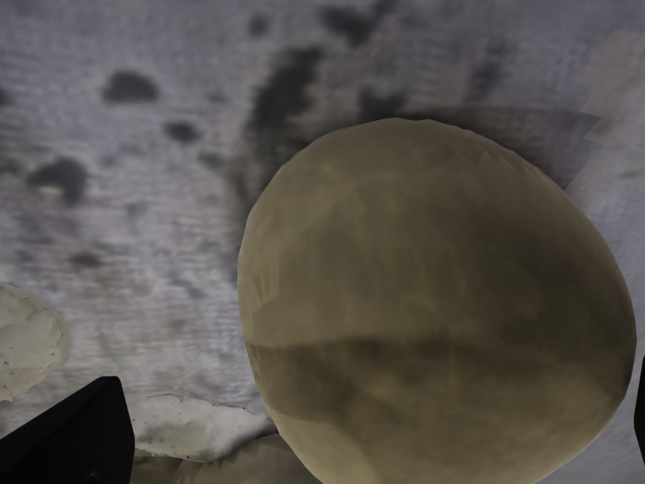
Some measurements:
Move the end effector until it points at the spot at column 496, row 36 — how far in each direction, sideways and vertical?
A) right: 1 inch, down: 2 inches
B) right: 1 inch, up: 2 inches
=> B
What's the image-vertical offset of the spot at column 586, row 220 from the gripper's line in the wrist camera?
A) down: 1 inch
B) up: 1 inch
=> B
am I lined up on the spot at column 12, row 344 to within 1 inch
A) Yes
B) No
=> B
Should the hand be moved left or right to match up with the spot at column 586, row 220?
A) right
B) left
=> A
